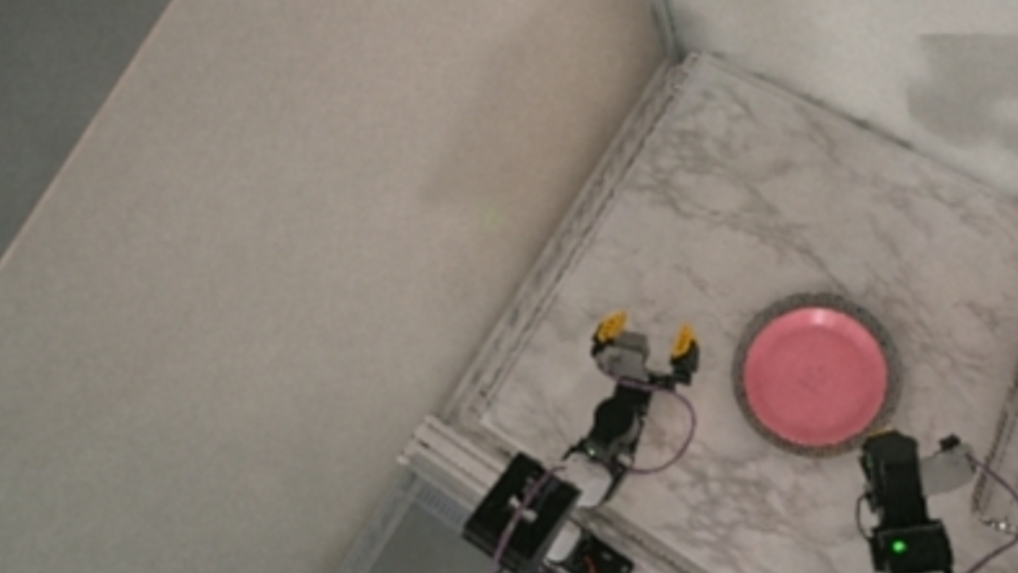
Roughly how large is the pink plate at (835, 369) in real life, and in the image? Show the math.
Real size ≈ 20.0 cm
Edges: (743, 375), (885, 375)
Apparent size = 885 - 743 = 142 px
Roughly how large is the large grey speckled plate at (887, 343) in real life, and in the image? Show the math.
Real size ≈ 24.5 cm
Edges: (731, 377), (903, 377)
Apparent size = 903 - 731 = 172 px
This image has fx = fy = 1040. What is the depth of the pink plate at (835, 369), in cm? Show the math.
Depth = focal length · real size / apparent size = 1040 · 20.0 / 142 = 146.5 cm
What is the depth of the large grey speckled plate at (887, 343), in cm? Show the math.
Depth = focal length · real size / apparent size = 1040 · 24.5 / 172 = 148.1 cm
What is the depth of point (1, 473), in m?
0.900
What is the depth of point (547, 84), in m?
1.436
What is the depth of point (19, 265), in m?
0.798
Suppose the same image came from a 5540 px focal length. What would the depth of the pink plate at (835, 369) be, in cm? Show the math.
Depth = focal length · real size / apparent size = 5540 · 20.0 / 142 = 780.3 cm
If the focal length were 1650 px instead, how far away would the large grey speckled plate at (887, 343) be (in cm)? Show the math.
Depth = focal length · real size / apparent size = 1650 · 24.5 / 172 = 235.0 cm
